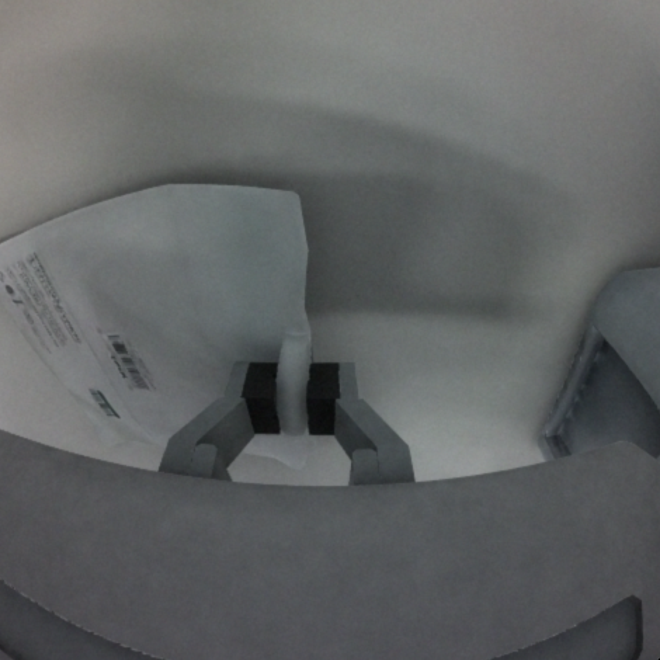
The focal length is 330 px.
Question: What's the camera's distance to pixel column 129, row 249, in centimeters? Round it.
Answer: 10 cm

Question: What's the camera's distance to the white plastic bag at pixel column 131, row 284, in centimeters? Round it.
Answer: 10 cm

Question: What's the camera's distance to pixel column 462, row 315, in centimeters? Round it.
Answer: 14 cm

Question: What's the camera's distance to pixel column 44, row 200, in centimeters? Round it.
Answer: 10 cm

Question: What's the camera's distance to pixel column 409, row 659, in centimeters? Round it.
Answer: 3 cm

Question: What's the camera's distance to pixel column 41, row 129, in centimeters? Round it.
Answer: 8 cm

